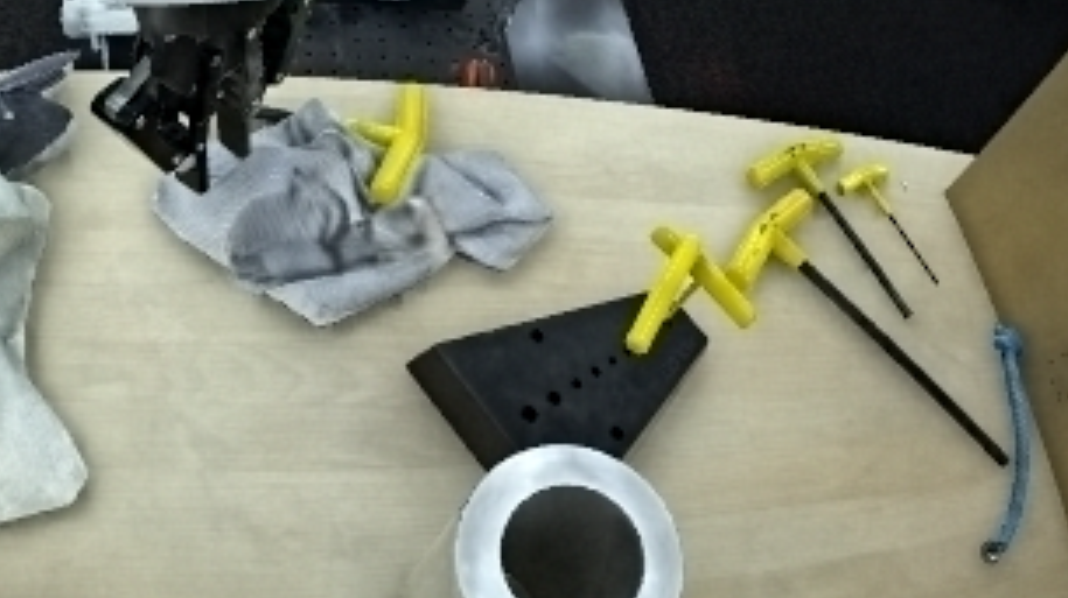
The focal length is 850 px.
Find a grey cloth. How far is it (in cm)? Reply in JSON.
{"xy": [334, 264], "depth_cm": 55.7}
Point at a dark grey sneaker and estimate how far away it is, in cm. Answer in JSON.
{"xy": [29, 145], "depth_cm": 51.7}
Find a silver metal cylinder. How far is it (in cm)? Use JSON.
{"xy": [583, 536], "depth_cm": 38.8}
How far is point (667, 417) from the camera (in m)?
0.561
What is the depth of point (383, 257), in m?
0.568
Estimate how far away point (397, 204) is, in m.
0.584
